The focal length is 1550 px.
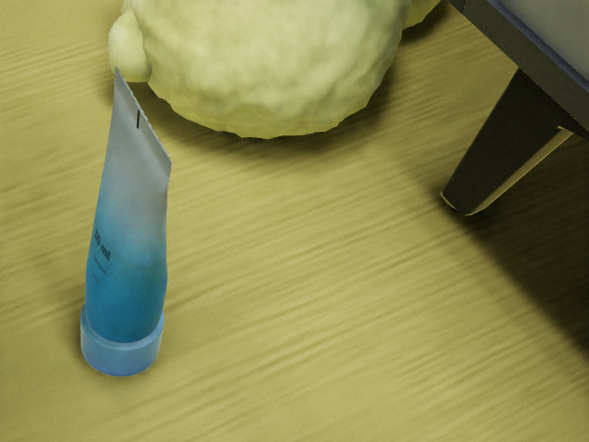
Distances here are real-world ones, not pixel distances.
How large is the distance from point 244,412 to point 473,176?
6.26 inches

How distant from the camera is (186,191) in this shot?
0.715 meters

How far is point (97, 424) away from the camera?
2.033 feet

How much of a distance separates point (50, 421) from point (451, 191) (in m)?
0.220

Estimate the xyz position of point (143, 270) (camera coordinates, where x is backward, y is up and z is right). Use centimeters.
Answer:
(-58.4, -1.9, -5.7)

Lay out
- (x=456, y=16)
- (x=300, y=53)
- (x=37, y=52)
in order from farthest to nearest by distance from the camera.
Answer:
(x=456, y=16)
(x=37, y=52)
(x=300, y=53)

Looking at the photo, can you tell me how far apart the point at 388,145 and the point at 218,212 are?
0.324ft

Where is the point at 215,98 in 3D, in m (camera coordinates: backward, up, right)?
(-0.702, 0.055, -0.036)

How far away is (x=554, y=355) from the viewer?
2.223 ft

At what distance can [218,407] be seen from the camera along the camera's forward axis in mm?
633

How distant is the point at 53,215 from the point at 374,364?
158mm

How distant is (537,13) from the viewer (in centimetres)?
60.7

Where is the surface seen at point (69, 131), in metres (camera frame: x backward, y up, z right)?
(-0.732, 0.042, -0.106)

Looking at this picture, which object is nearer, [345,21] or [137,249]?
[137,249]

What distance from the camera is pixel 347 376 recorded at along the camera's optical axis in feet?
2.145

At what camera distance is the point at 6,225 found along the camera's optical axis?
26.99 inches

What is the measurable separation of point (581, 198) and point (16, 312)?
27.7 centimetres

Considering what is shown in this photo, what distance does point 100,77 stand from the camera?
0.760 metres

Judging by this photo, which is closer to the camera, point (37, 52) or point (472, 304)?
point (472, 304)

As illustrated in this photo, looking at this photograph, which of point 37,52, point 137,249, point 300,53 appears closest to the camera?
point 137,249

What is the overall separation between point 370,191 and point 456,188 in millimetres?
42

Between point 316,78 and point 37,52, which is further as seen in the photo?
point 37,52

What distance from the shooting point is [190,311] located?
0.666 m
